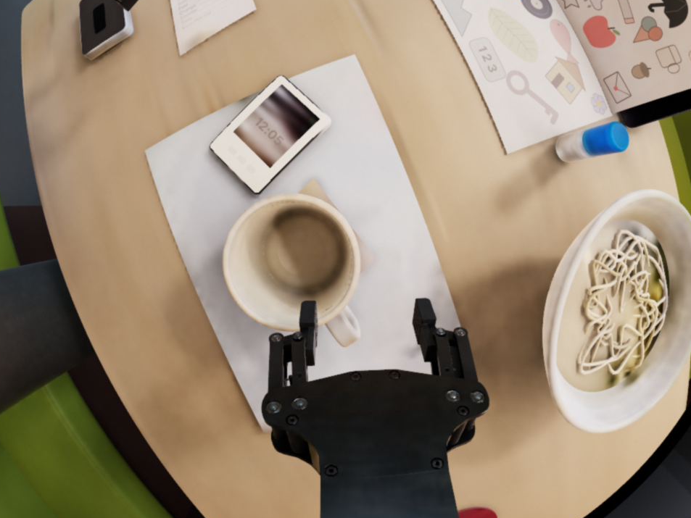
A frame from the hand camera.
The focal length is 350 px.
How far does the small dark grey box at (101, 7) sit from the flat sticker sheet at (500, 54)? approximately 41.0 centimetres
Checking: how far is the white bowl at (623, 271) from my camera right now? approximately 22.6 centimetres
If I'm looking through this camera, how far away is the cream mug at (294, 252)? approximately 28.1 centimetres
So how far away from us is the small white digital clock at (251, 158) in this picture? approximately 26.9 centimetres
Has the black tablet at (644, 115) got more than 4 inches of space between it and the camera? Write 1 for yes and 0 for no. 1
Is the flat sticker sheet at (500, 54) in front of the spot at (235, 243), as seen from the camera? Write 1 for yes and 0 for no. 0
